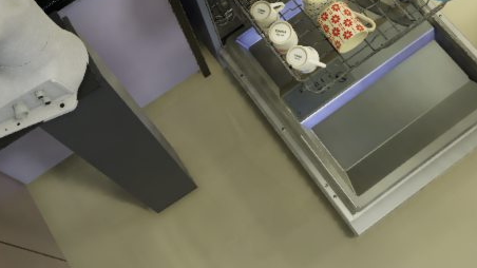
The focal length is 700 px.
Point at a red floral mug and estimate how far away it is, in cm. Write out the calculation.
Pixel: (344, 37)
Edge pixels: (326, 7), (361, 42)
Apparent size = √((361 − 326)² + (42 − 7)²) = 49 px
True size ≈ 12.1 cm
Distance from the camera = focal length × true size / apparent size = 700 × 12.1 / 49 = 172.9 cm
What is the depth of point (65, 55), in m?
1.13
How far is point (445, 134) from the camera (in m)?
1.86
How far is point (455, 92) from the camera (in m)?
1.93
